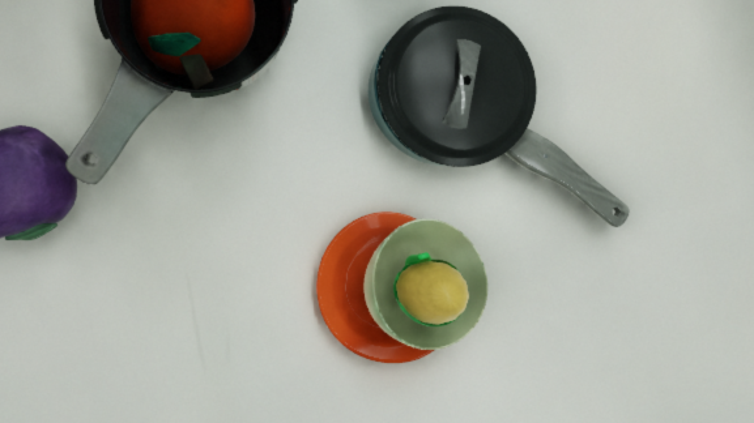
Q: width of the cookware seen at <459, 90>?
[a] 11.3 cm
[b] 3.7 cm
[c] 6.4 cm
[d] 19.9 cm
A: [a] 11.3 cm
